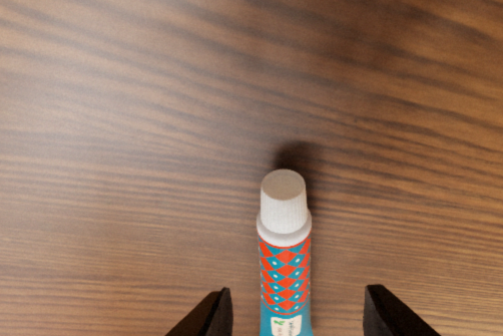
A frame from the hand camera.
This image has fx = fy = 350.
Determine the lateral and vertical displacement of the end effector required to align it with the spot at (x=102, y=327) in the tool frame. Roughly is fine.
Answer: 5 inches to the left, then 4 inches down
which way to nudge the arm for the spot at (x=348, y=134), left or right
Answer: right
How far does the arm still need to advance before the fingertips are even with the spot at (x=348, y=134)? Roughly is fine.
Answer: 2 inches
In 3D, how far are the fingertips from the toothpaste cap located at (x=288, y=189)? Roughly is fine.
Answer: 2 inches
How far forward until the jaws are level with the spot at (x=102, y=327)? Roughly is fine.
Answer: 4 inches
